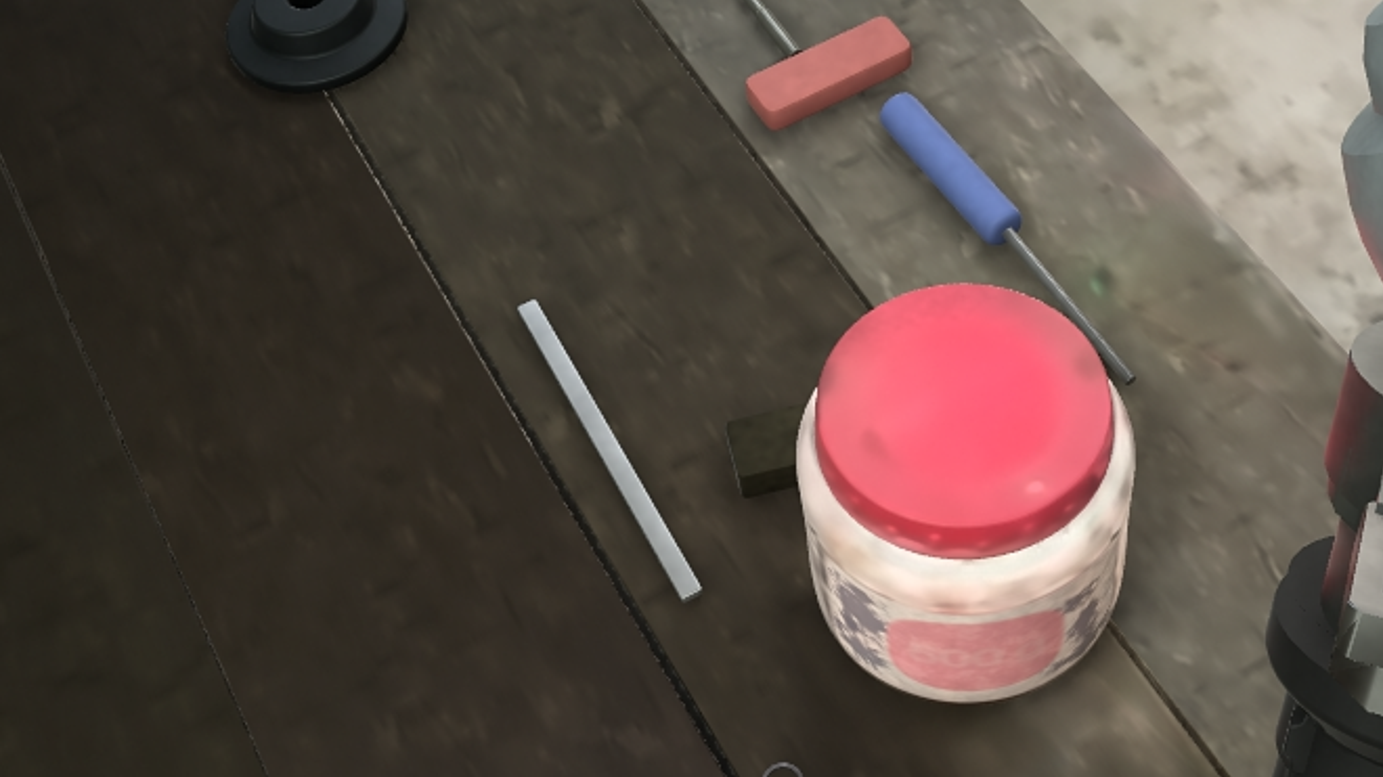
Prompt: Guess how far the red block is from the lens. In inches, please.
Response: 33.8 inches

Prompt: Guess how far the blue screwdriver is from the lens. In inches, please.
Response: 32.8 inches

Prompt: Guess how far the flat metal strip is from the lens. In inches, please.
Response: 29.5 inches

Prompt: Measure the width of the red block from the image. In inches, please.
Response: 1.1 inches

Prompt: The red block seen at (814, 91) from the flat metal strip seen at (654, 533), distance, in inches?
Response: 9.1 inches

